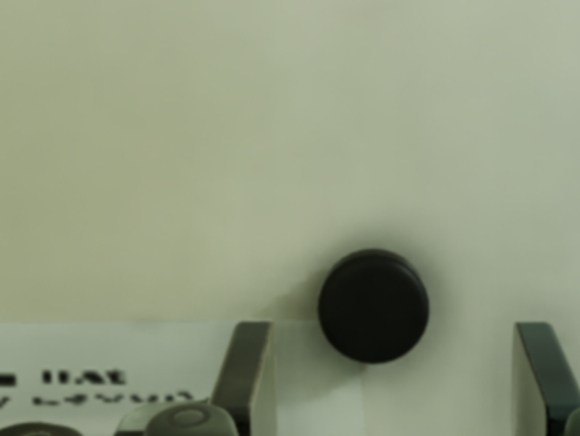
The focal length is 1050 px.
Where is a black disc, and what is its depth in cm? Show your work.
Position in the image: (371, 321)
Edge pixels: (373, 248), (373, 364)
Apparent size = 364 − 248 = 116 px
Actual size ≈ 2.2 cm
Distance from the camera = focal length × actual size ÷ apparent size = 1050 × 2.2 ÷ 116 = 19.9 cm
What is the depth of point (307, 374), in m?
0.210
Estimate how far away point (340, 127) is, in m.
0.199
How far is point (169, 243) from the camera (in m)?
0.204
